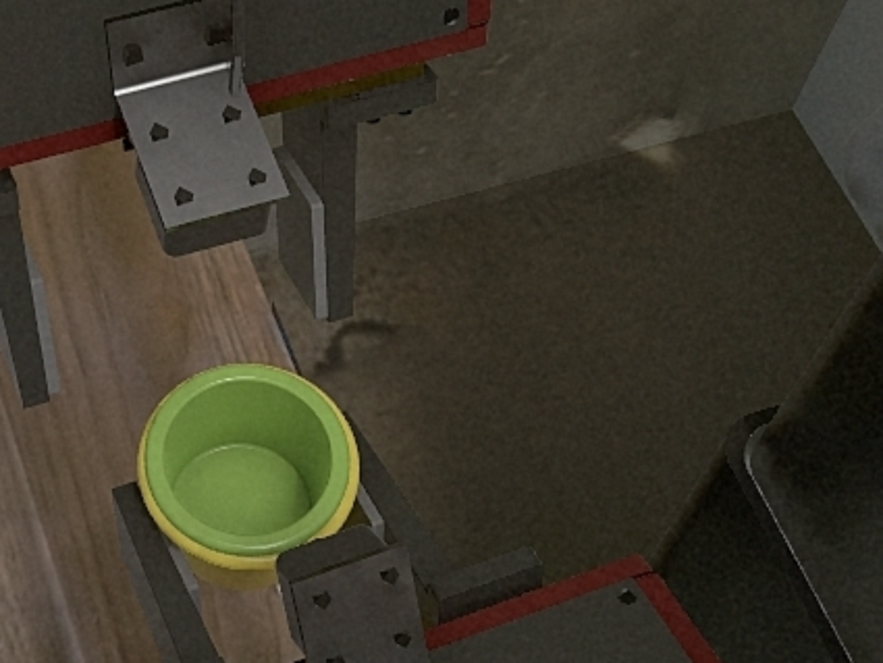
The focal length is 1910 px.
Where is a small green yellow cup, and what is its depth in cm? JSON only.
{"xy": [252, 474], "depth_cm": 50.7}
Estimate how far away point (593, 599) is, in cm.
44.0
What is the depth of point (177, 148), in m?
0.397
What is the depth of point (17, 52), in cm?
39.2
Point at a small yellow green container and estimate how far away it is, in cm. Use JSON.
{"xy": [210, 572], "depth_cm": 48.8}
